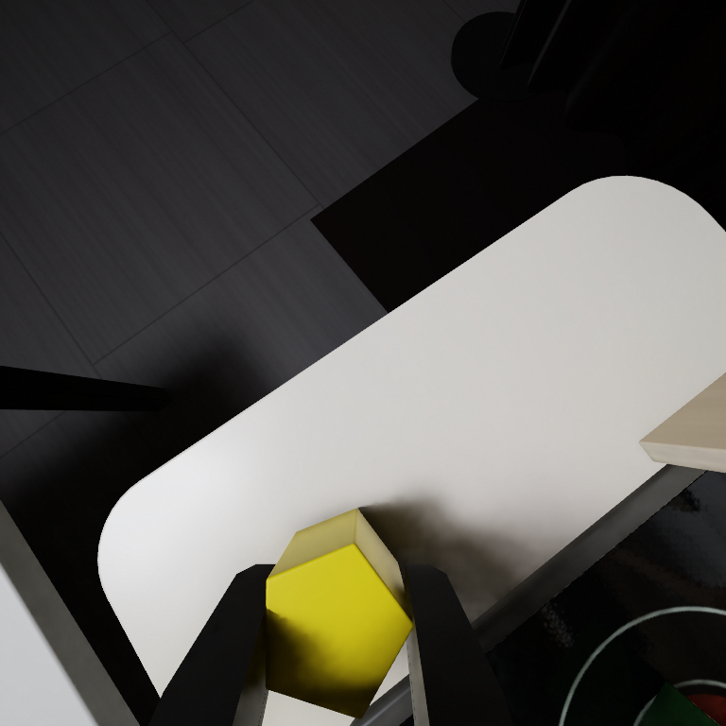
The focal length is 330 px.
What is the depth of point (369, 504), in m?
0.128
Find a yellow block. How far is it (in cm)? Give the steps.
Pixel: (342, 667)
Edges: (269, 575), (400, 648)
Span in pixels = sqrt((400 - 269)^2 + (648 - 575)^2) = 150 px
Real span: about 3.8 cm
Depth = focal length * real span / span in pixels = 330 * 3.8 / 150 = 8.4 cm
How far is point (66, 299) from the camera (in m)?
0.715
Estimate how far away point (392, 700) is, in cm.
11.5
